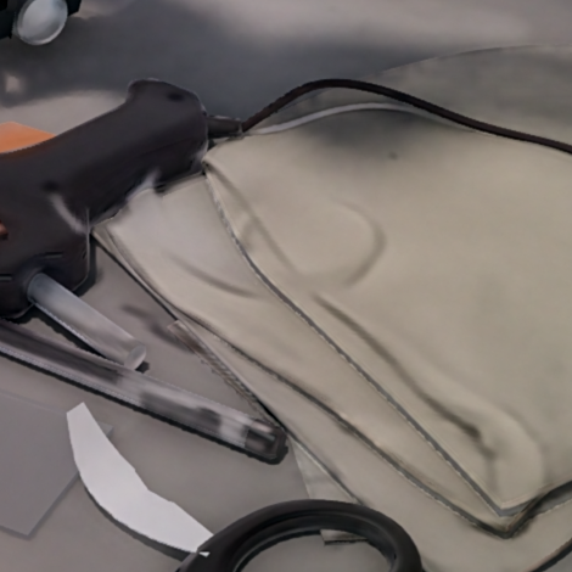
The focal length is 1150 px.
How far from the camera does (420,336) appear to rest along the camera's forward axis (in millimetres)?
303

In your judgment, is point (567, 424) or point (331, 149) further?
point (331, 149)

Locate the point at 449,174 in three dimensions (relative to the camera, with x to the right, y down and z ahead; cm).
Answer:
(5.1, -3.5, 35.3)

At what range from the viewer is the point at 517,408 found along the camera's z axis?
28.3 cm

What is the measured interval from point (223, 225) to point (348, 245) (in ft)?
0.129

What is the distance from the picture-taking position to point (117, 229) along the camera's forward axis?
1.098ft

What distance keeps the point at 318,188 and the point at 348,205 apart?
0.012 meters

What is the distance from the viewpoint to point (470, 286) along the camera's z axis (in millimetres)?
318

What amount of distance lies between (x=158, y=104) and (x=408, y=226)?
0.303 feet

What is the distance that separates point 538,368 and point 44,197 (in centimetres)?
14.4

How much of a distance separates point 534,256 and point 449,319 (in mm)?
37

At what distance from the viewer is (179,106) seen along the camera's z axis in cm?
36.6

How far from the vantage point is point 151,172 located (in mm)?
348

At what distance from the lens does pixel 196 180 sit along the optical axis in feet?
1.173

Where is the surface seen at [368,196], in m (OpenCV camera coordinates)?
(0.025, -0.027, 0.346)

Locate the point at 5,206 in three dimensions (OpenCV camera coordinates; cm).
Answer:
(-7.8, -2.2, 32.3)

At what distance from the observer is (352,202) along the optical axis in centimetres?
34.3

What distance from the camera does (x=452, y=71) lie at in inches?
15.94
